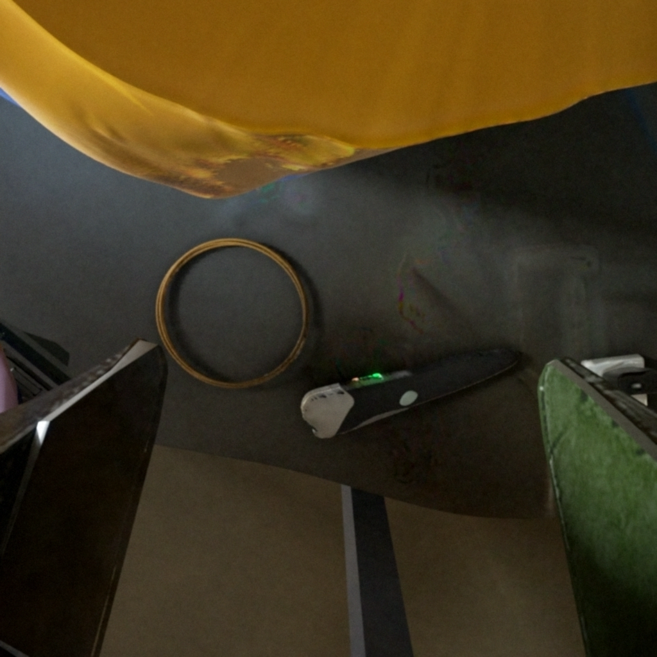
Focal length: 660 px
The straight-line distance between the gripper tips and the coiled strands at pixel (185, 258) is 0.399 meters.
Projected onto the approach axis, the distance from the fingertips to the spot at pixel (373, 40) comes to 0.090 meters.
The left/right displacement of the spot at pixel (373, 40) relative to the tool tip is 0.004 meters right.
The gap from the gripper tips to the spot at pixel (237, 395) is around 0.428 meters.
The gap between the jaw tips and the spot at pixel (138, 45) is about 0.091 meters.
